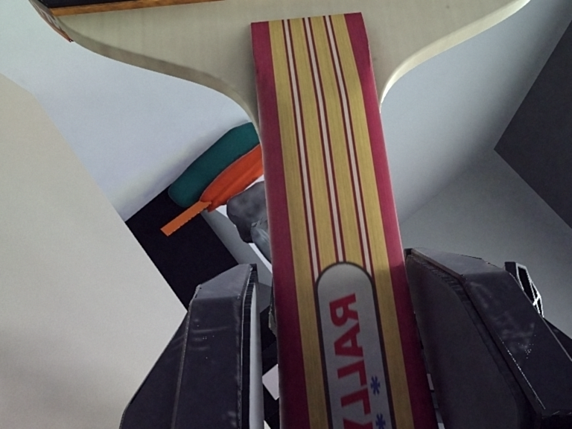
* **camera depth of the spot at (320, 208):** 9.6 cm
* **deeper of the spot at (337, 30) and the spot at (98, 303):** the spot at (98, 303)
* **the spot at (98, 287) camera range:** 63.8 cm
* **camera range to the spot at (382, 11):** 11.8 cm
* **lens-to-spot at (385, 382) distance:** 8.7 cm
